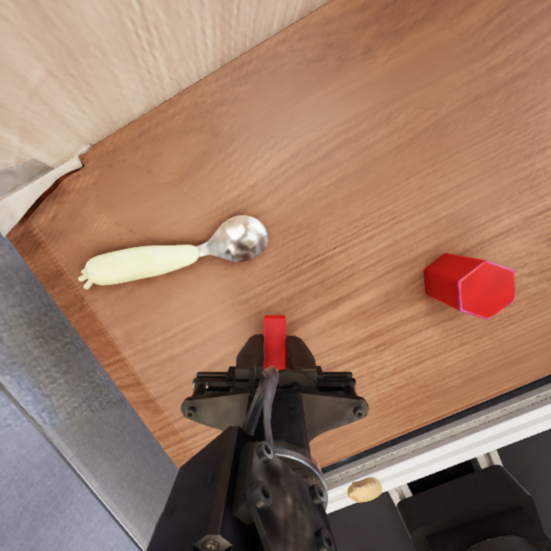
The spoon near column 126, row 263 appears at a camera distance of 7.4 in.
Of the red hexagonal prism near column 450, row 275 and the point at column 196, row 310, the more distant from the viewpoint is the point at column 196, row 310.
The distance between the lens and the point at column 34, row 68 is 4.5 in.
